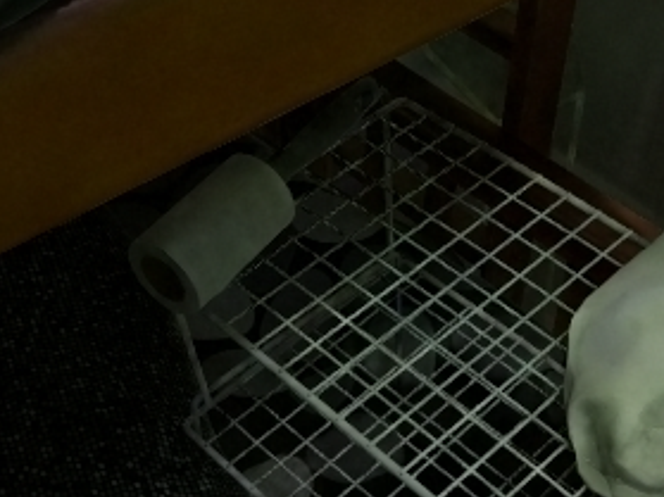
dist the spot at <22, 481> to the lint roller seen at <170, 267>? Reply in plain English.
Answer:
Close to 11.2 inches.
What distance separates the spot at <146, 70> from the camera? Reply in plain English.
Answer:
That's 18.5 inches.
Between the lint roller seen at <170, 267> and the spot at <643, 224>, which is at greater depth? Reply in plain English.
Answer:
The spot at <643, 224> is more distant.
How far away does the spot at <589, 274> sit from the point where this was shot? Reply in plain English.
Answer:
About 50.0 inches from the camera.
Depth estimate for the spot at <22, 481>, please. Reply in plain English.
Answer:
It's 39.7 inches away.
